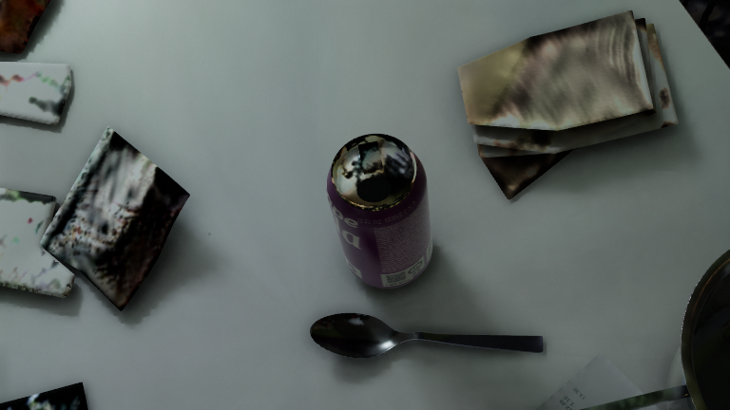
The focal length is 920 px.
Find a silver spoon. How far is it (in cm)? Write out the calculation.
Pixel: (327, 330)
Edge pixels: (311, 335), (542, 335)
Apparent size = 542 − 311 = 231 px
True size ≈ 16.3 cm
Distance from the camera = focal length × true size / apparent size = 920 × 16.3 / 231 = 64.9 cm
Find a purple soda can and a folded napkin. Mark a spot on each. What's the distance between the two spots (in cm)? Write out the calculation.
Purple soda can: at (376, 177), depth ≈ 58.6 cm
Folded napkin: at (596, 73), depth ≈ 72.5 cm
Offset across the image ≈ 19.5 cm
Depth offset = 72.5 − 58.6 = 13.9 cm
Total distance = √(offset across the image² + depth offset²) = √(19.5² + 13.9²) = 23.9 cm
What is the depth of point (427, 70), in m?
0.767
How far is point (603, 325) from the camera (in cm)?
64.6
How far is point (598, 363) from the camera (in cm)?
63.3
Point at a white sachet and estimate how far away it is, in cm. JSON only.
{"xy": [41, 101], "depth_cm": 78.6}
